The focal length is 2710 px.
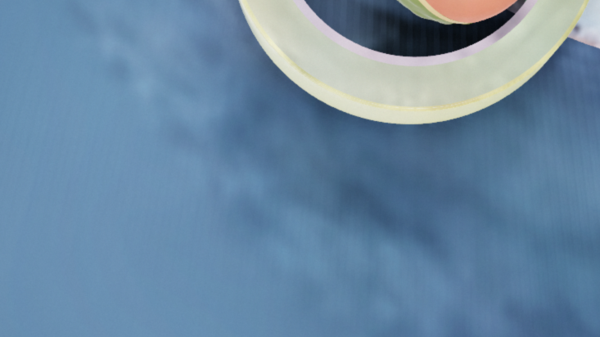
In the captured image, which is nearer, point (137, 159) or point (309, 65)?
point (309, 65)

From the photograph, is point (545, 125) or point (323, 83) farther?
point (545, 125)

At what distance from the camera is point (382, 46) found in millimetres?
781

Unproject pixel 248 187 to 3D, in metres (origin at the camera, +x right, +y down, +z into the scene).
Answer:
(-0.015, 0.006, 0.779)

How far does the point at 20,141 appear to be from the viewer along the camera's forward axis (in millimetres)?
781

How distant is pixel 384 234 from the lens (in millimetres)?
778

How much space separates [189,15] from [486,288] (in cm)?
11.6

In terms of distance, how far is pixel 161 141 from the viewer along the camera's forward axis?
78.0 cm

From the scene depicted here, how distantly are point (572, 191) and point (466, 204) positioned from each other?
3.1 cm

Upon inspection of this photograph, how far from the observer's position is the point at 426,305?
77.7cm

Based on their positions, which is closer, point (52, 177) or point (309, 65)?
point (309, 65)

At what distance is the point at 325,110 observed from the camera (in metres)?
0.781

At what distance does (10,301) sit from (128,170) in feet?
0.166

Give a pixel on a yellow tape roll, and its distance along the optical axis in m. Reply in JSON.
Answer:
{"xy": [455, 78], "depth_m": 0.732}

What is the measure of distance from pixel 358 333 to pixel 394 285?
1.7 cm

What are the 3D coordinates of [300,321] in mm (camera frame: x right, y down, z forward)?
(0, 44, 777)

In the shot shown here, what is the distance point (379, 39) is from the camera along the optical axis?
782mm

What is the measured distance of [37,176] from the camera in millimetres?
780
